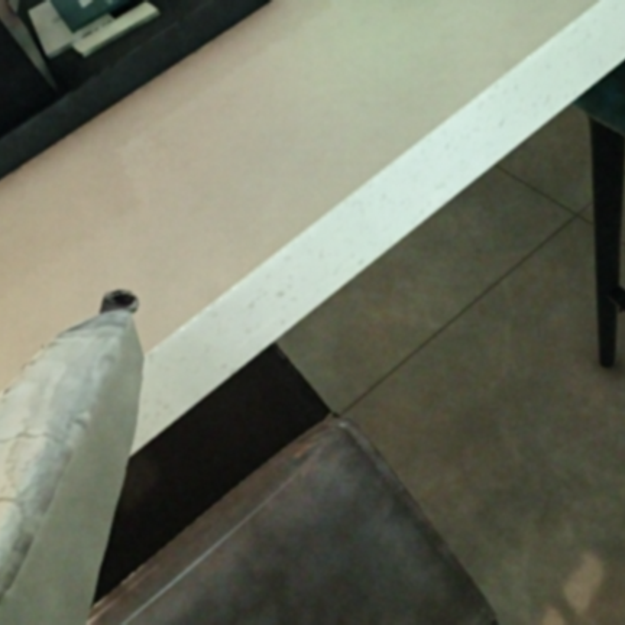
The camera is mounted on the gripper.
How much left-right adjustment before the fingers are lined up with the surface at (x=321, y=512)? 0.051 metres to the left
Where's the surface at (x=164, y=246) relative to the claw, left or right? Left
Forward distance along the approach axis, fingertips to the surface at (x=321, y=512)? 0.155 metres
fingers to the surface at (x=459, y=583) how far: 0.431 metres
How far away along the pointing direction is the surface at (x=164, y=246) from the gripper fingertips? 0.233 metres
